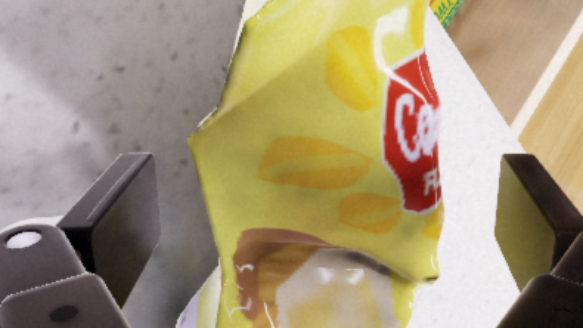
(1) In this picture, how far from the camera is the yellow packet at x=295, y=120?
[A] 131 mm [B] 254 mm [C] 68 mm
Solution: [A] 131 mm
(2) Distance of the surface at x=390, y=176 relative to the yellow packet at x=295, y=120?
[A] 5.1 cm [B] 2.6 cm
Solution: [B] 2.6 cm
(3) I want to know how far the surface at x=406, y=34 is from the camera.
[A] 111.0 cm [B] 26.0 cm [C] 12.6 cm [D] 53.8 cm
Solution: [C] 12.6 cm
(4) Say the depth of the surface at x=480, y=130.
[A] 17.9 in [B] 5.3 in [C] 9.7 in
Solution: [C] 9.7 in
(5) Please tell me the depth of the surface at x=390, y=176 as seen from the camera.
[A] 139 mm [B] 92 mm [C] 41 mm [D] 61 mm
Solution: [A] 139 mm
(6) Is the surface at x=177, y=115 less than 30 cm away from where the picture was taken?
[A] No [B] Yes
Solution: [B] Yes
